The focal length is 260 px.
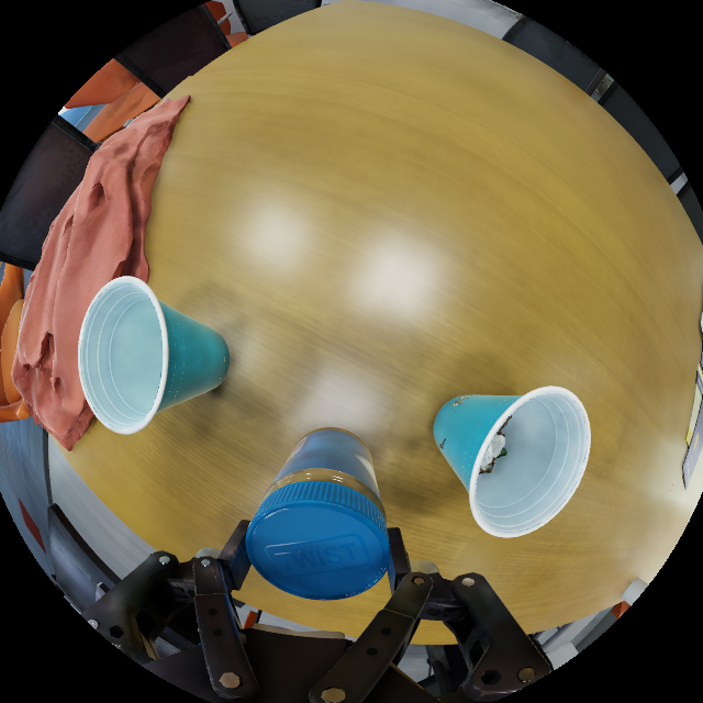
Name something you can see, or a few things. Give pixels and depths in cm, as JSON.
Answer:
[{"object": "teal cup", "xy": [181, 358], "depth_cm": 13.5}, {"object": "salmon-pink cloth", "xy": [120, 182], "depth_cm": 17.8}]

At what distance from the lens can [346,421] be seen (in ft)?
0.75

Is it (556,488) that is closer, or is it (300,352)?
(556,488)

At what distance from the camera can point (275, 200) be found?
0.775 ft

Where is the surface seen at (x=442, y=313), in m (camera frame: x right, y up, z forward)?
(0.085, 0.036, 0.233)

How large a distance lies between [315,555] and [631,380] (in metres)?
0.47

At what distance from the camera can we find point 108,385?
13.0cm

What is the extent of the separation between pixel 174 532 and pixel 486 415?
367 millimetres

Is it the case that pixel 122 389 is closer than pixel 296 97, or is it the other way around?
pixel 122 389

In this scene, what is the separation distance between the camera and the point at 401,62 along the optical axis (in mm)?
253

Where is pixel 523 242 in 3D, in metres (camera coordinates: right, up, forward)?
(0.199, 0.127, 0.238)

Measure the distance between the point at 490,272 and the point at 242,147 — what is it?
1.096 feet

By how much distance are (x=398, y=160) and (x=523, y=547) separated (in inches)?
20.08

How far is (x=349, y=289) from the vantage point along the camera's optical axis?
233 millimetres

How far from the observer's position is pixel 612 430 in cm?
23.0

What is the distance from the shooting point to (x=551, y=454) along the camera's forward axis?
0.14 m

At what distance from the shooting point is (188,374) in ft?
0.48

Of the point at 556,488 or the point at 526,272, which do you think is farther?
the point at 526,272
